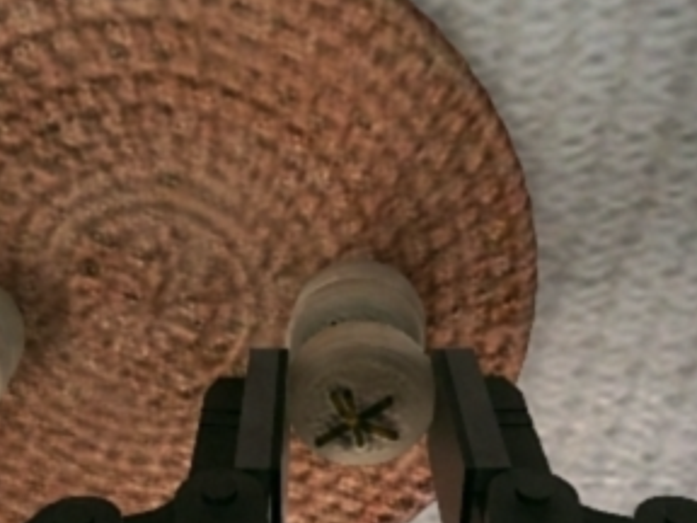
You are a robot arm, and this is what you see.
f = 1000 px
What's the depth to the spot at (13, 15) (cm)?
17.5 centimeters
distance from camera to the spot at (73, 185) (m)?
0.188 meters
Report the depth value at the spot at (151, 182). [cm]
18.9 centimeters
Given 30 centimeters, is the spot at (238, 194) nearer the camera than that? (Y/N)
Y
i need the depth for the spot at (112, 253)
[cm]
19.5 centimeters
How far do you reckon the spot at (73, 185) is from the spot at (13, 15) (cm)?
3.2 centimeters
